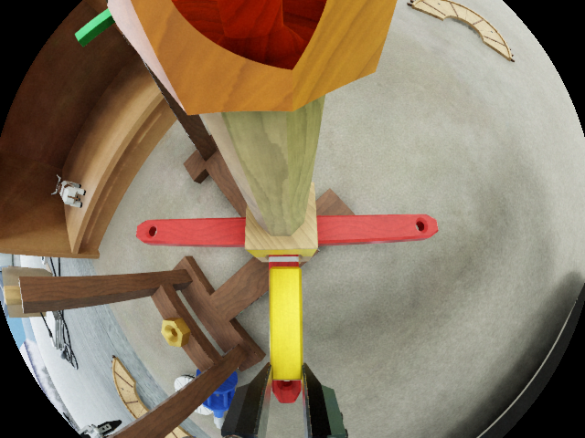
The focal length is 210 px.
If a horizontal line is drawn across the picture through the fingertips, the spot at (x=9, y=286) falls above it.
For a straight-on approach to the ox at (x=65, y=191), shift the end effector 36.5 centimeters left and 13.6 centimeters up.
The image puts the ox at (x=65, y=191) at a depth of 19.2 centimeters.
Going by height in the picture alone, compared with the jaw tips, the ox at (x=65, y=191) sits higher.
